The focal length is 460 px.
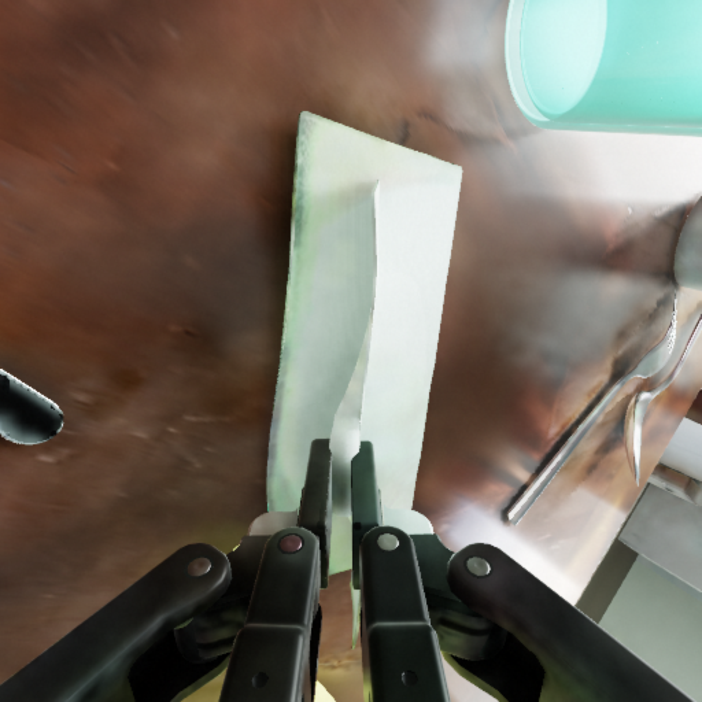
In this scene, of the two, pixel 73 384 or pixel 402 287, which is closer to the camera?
pixel 73 384

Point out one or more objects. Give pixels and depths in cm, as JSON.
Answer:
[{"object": "utensil", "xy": [650, 365], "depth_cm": 30.4}, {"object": "spoon", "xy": [630, 425], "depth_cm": 31.6}]

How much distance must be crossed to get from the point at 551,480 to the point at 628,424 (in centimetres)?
7.0

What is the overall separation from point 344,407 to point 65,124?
0.319 ft

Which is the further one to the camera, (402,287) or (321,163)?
(402,287)

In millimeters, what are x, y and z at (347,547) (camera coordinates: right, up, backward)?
(-1, -83, -195)

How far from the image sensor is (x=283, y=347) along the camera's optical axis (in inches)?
5.70

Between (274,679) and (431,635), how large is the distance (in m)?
0.026

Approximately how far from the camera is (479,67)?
0.522 ft

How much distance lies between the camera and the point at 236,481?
0.514 ft

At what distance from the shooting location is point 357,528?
0.109m

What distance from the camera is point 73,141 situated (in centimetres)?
10.1

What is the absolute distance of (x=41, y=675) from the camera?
0.075m

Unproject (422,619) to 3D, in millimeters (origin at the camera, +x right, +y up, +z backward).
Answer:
(13, -49, -84)

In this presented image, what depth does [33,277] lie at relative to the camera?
0.105 m

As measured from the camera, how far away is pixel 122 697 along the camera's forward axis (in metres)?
0.081

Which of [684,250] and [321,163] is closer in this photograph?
[321,163]

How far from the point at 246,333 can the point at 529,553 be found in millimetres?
283
